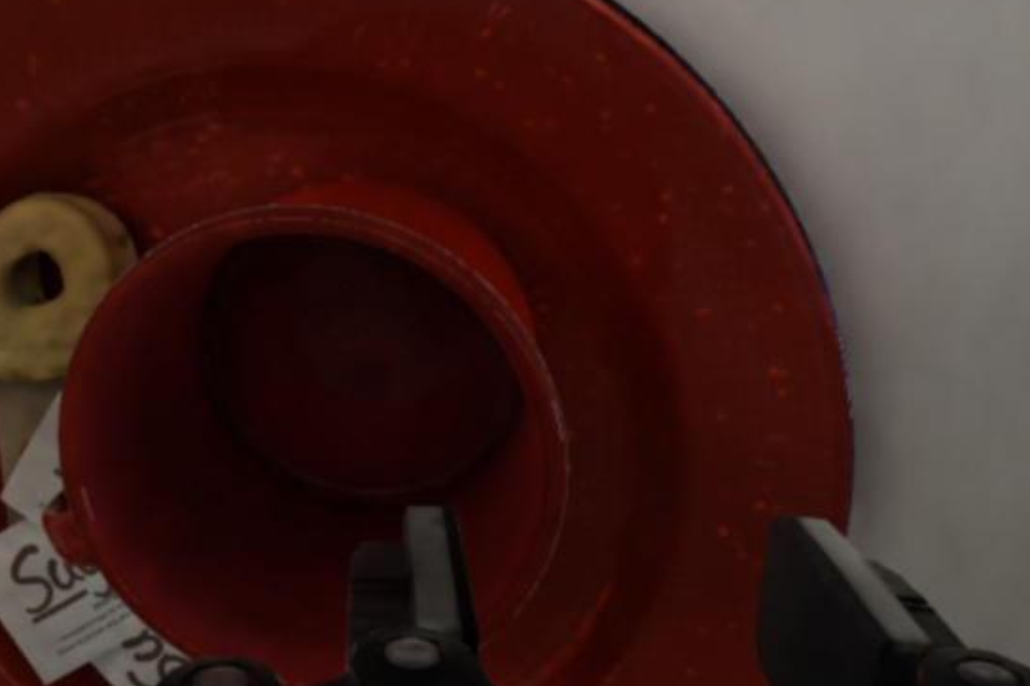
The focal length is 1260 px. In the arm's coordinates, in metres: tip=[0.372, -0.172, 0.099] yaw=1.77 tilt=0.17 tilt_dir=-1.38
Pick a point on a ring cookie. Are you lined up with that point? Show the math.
Ring cookie: pixel (0, 283)
Going straight down, the gripper lands at: (584, 338)
Gap right in the image: about -0.135 m
Gap up in the image: about 0.008 m
Image right, in the arm's axes = (cos(yaw), sin(yaw)) = (cos(1.77), sin(1.77)) = (-0.198, 0.980)
Image up, in the arm's axes = (-sin(yaw), cos(yaw)) = (-0.980, -0.198)
Move = gap right * image right + gap up * image up = -0.135 * (-0.198, 0.980) + 0.008 * (-0.980, -0.198) = (0.019, -0.134) m
New position = tip + move = (0.372, -0.172) + (0.019, -0.134) = (0.391, -0.306) m
Distance to move = sqrt(0.019^2 + (-0.134)^2) = 0.135 m
Lined up (within 0.02 m)? 0.135 >= 0.02, so no
